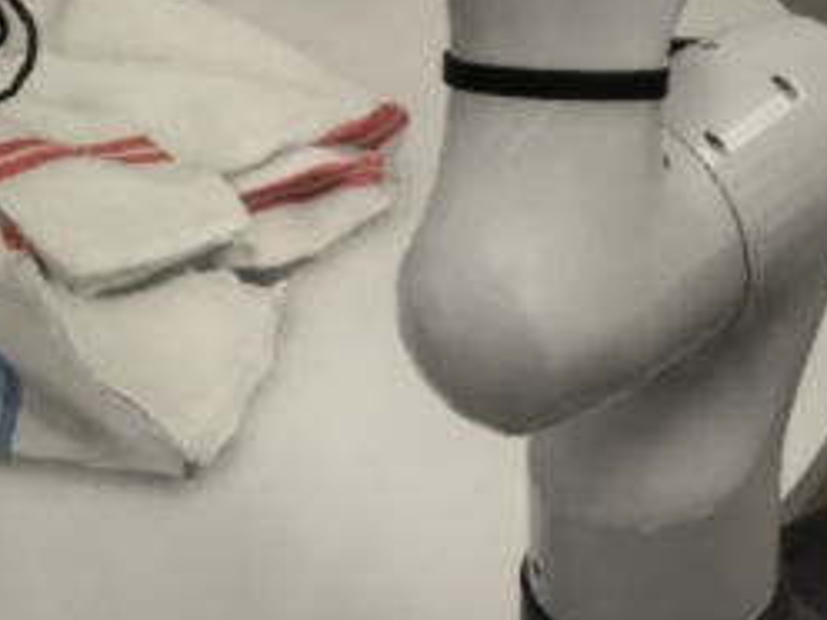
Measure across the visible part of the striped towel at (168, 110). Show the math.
Physical size ≈ 19.5 cm
Edges: (53, 48), (369, 219)
Size in the image = √((369 − 53)² + (219 − 48)²) = 359 px
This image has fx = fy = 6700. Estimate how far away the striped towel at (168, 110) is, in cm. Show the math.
Distance = focal length × physical size / size in the image = 6700 × 19.5 / 359 = 363.9 cm
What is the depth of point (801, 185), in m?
2.81
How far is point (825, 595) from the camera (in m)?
3.25
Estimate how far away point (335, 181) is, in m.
3.59
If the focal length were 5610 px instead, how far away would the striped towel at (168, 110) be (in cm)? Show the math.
Distance = focal length × physical size / size in the image = 5610 × 19.5 / 359 = 304.7 cm
